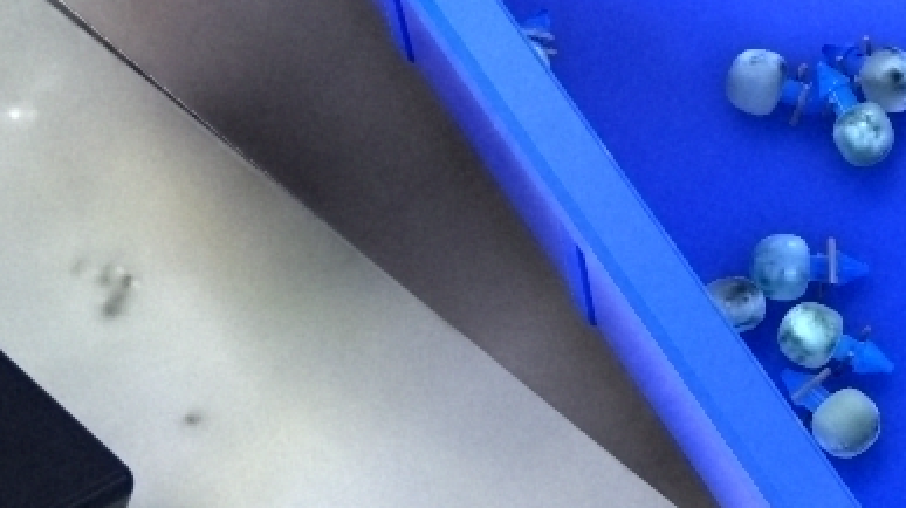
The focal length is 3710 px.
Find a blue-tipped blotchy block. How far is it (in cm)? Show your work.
Location: (804, 345)
Edge pixels: (782, 325), (889, 360)
Size in pixels = sqrt((889 - 782)^2 + (360 - 325)^2) = 113 px
Actual size: about 2.3 cm
Distance = focal length * actual size / size in pixels = 3710 * 2.3 / 113 = 75.5 cm
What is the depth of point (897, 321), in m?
0.749
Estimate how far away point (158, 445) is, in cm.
76.3
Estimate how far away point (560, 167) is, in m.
0.668
